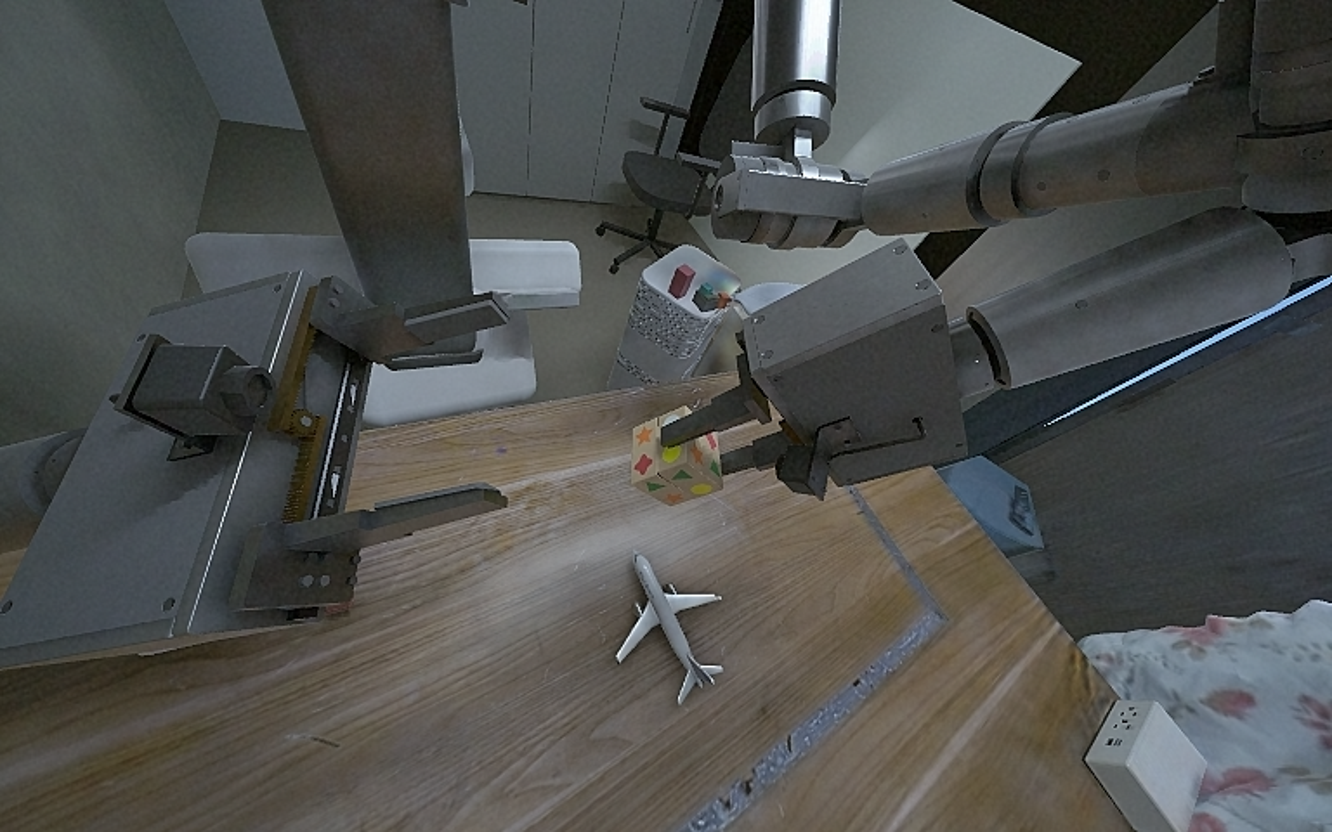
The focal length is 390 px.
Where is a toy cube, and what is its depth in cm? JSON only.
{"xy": [652, 472], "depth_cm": 26.8}
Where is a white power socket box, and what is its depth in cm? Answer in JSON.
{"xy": [1162, 760], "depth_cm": 45.9}
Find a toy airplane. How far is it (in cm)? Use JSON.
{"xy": [666, 609], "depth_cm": 40.1}
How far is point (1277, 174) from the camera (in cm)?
14.1
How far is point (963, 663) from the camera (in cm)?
50.2
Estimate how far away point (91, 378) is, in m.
0.925
